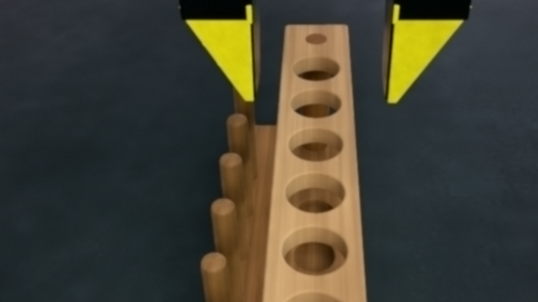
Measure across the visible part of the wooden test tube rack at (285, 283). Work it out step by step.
Real size: about 5.9 cm
Edges: (212, 217), (359, 207)
Apparent size = sqrt((359 - 212)^2 + (217 - 207)^2) = 147 px
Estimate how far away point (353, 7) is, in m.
0.55
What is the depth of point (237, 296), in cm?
29.4
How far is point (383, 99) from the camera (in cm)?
44.7
